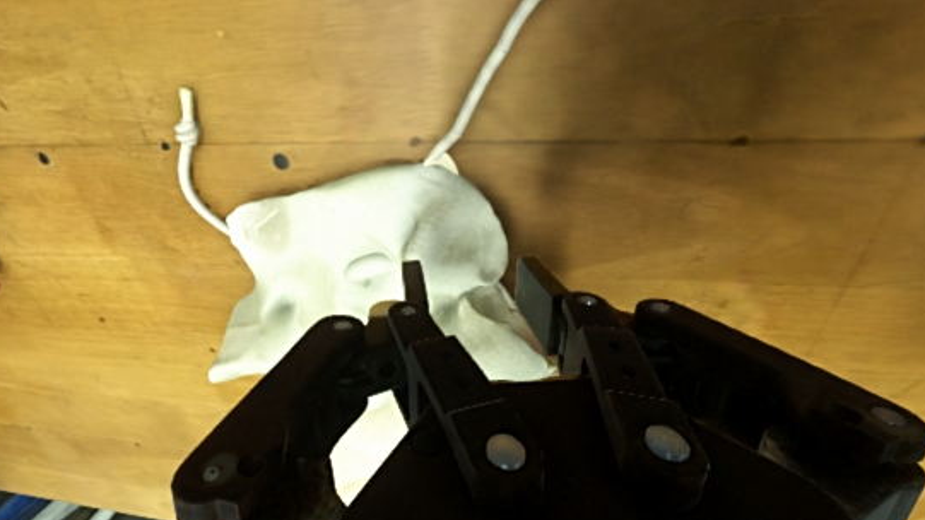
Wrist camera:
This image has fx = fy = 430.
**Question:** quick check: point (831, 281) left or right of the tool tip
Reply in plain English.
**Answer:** The side of the gripper that point (831, 281) is on is the right.

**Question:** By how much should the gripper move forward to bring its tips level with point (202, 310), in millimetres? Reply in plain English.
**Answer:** In the pointing direction, the distance still to close between the jaws and point (202, 310) is 128 millimetres.

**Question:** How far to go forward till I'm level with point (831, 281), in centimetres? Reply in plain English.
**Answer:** Along the gripper's pointing direction, point (831, 281) lies ahead of the fingertips by 2.7 centimetres.

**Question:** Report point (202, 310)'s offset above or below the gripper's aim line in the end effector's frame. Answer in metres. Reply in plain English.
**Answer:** In the gripper's frame, the vertical correction needed to align with point (202, 310) is 0.074 metres down.

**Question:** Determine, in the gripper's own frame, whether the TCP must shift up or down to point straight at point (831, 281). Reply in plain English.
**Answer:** To aim directly at point (831, 281), the end effector must shift, in its own frame, down.

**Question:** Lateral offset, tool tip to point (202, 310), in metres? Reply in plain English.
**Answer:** I need to move sideways to line up with point (202, 310), and the move is 0.168 metres to the left.

